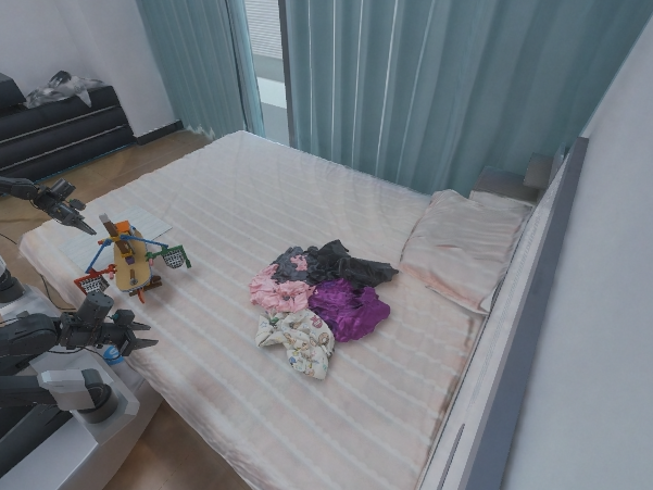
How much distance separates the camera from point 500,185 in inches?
65.73

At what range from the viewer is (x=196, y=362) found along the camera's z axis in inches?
40.99

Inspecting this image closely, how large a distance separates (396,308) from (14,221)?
2.76 m

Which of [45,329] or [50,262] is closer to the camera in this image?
[45,329]

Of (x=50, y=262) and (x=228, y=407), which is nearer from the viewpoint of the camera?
(x=228, y=407)

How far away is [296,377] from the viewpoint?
3.297 ft

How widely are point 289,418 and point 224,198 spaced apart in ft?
3.94

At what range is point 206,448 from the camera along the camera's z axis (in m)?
1.20

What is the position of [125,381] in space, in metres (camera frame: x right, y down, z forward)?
(-0.747, 0.509, 1.141)

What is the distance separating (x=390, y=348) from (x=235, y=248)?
2.655 ft

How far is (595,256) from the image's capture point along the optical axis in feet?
1.75

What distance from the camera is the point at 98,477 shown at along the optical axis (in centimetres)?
102.8

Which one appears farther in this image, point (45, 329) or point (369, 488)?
point (369, 488)

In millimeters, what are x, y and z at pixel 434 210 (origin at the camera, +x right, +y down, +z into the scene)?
(518, -167, 1509)

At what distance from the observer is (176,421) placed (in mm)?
1272

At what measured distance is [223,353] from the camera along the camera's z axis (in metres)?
1.06

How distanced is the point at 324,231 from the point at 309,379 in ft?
2.33
